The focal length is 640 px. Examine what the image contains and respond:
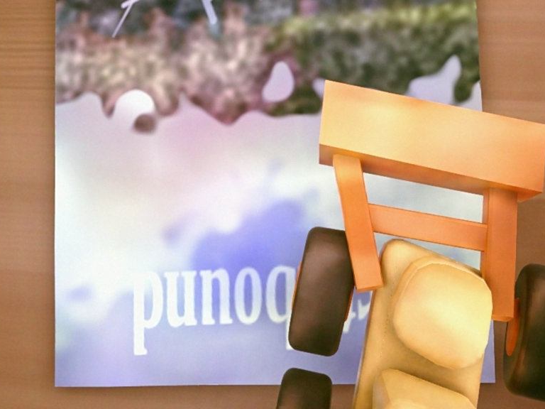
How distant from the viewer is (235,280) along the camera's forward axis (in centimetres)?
29.3

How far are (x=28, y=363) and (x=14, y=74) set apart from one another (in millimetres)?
141

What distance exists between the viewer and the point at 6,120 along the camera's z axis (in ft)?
1.029

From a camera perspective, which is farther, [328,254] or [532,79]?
[532,79]

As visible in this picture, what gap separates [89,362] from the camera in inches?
11.75

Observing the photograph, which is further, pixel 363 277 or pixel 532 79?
pixel 532 79

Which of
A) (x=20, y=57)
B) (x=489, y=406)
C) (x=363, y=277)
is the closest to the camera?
(x=363, y=277)

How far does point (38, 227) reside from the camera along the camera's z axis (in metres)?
0.310

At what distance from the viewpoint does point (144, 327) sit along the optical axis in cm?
29.7

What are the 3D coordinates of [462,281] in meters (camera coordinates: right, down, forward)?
(0.044, 0.018, 0.149)

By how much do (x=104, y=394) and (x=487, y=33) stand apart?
0.797ft

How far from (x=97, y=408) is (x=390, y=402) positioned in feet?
0.670

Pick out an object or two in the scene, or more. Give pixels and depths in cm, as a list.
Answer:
- toy excavator (424, 331): 14.9 cm

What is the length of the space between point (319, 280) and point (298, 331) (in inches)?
0.57

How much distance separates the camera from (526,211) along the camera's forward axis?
28.7 centimetres

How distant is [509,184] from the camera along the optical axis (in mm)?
158

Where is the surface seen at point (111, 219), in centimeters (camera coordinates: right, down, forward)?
(-7.6, 0.7, 30.0)

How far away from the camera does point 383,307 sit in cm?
16.7
